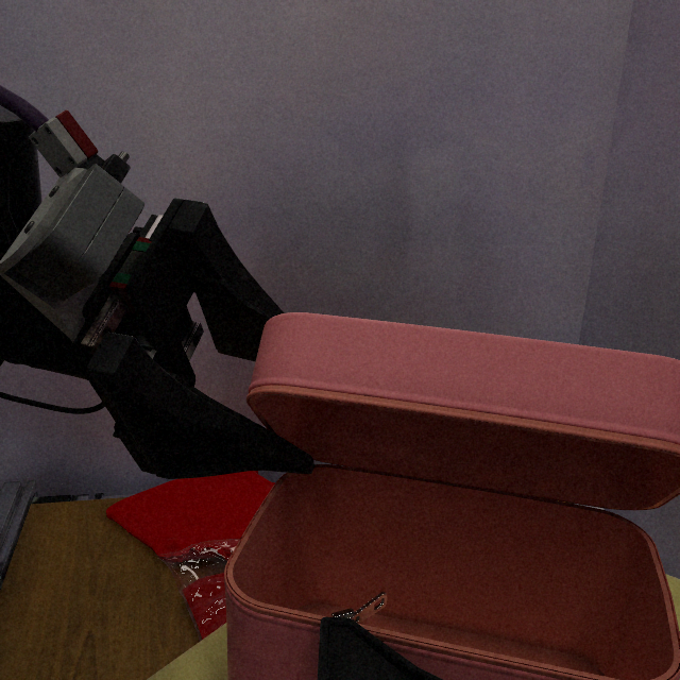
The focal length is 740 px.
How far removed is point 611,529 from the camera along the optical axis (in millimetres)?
386

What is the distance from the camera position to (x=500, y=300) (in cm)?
101.2

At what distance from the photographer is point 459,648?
294 millimetres

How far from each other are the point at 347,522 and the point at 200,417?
13.1cm

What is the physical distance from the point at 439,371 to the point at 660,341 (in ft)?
2.203

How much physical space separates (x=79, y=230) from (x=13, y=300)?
0.111 m

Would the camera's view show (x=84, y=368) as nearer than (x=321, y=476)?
Yes

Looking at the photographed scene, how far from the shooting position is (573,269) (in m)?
1.011

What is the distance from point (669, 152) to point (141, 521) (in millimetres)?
758

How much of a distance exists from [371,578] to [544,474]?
0.121 metres

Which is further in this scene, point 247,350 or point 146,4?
point 146,4

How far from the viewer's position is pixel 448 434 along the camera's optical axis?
41.5cm

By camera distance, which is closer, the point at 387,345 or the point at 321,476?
the point at 387,345

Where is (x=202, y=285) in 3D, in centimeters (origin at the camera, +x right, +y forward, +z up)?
(-6.9, 37.5, 2.8)

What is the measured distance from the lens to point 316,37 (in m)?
0.852

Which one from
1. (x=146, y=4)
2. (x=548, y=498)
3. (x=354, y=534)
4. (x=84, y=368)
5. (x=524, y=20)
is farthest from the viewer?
(x=524, y=20)

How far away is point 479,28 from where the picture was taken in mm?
876

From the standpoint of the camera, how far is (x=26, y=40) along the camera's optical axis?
808 millimetres

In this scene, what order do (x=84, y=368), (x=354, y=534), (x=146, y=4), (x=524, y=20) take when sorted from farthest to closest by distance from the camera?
(x=524, y=20), (x=146, y=4), (x=354, y=534), (x=84, y=368)

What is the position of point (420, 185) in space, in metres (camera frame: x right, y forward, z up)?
(0.101, 0.935, 0.195)

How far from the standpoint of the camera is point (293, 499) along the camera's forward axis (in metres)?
0.417

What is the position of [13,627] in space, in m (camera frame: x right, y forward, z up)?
(-0.331, 0.751, -0.291)

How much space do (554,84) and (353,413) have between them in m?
0.656
